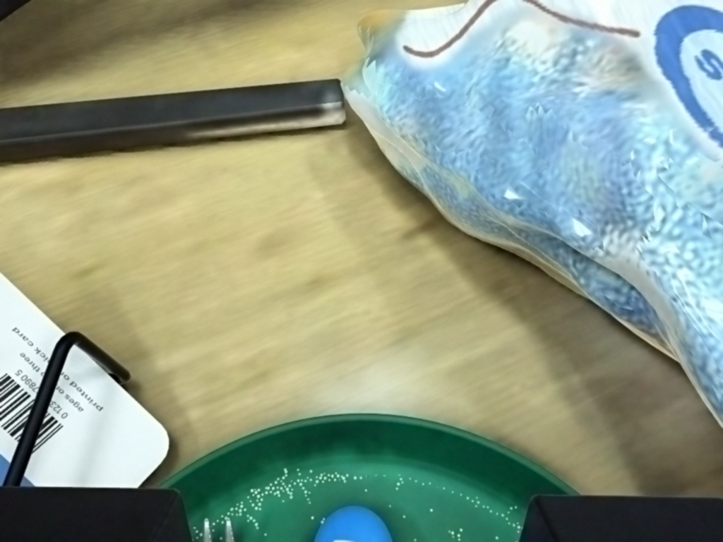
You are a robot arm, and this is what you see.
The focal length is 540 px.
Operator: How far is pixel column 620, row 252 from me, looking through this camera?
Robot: approximately 139 mm
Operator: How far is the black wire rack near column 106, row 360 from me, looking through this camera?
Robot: approximately 161 mm
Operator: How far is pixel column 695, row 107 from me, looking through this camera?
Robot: approximately 126 mm
